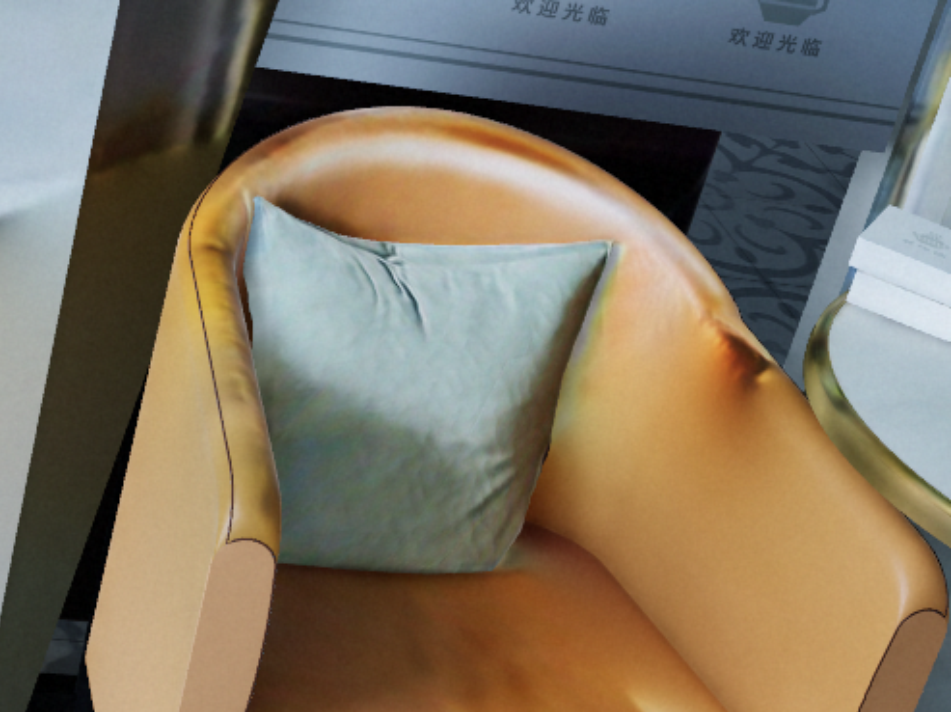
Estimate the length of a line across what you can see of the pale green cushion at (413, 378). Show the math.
Physical size ≈ 32.7 cm
Edge pixels: (392, 572), (429, 245)
Size in the image = √((429 - 392)² + (572 - 245)²) = 329 px
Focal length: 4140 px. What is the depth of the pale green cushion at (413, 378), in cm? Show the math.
Depth = focal length × physical size / size in the image = 4140 × 32.7 / 329 = 411.5 cm
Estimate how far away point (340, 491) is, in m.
3.985
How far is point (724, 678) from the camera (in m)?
4.008
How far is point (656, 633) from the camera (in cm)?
408.2
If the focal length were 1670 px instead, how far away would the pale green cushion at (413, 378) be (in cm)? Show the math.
Depth = focal length × physical size / size in the image = 1670 × 32.7 / 329 = 166.0 cm
